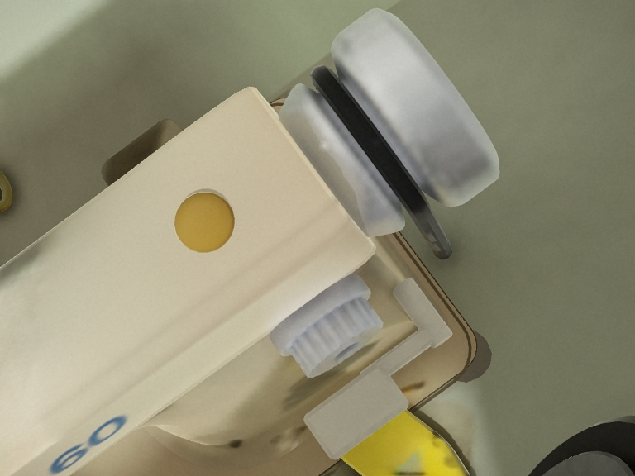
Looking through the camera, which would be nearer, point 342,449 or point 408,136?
point 408,136

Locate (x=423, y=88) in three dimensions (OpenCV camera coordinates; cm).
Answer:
(4.3, -6.1, 69.2)

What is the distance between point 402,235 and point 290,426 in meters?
0.116

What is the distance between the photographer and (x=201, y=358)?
2.348 feet

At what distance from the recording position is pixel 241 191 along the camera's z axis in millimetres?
687

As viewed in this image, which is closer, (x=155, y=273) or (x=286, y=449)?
(x=155, y=273)

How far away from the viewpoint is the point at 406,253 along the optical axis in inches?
35.09

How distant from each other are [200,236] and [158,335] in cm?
4.4

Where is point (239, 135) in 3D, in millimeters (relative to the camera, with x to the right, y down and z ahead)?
(-32, -41, 691)

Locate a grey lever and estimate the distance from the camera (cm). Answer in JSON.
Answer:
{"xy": [351, 419], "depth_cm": 80.4}

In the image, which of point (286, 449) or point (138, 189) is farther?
point (286, 449)

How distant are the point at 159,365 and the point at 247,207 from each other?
0.075 meters

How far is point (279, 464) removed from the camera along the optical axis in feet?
2.905

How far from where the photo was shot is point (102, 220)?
0.694 metres

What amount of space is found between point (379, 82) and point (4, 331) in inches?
7.23

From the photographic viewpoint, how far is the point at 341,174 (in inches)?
27.72

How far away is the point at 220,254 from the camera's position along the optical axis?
685mm

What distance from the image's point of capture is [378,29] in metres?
0.708
